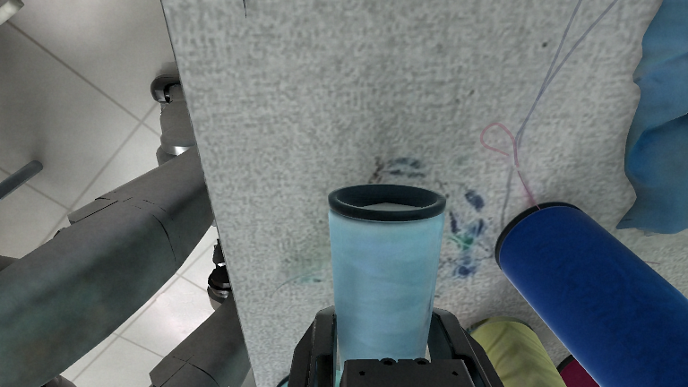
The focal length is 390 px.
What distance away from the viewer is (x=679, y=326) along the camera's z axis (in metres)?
0.162

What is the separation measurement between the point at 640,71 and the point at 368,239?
177 mm

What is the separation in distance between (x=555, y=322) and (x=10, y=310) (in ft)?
1.140

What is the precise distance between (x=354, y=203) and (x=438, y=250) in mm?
40

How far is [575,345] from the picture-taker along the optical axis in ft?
0.624

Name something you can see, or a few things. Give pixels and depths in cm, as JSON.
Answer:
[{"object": "light blue thread spool", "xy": [373, 294], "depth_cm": 15.4}]

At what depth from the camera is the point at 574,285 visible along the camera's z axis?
0.643 feet

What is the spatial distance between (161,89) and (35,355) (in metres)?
0.619

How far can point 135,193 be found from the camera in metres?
0.395

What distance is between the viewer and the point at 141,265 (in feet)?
1.137

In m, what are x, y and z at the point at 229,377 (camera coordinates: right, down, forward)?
(-0.149, 0.241, 0.504)

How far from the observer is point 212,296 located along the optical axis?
2.143 feet

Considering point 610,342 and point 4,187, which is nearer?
point 610,342

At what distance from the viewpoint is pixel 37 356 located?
283 mm

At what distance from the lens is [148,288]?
1.182 ft

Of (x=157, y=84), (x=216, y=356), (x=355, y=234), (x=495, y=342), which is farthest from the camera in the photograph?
(x=157, y=84)

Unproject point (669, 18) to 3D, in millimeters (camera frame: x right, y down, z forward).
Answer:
(158, -85, 187)

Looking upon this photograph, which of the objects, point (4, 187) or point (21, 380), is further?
point (4, 187)
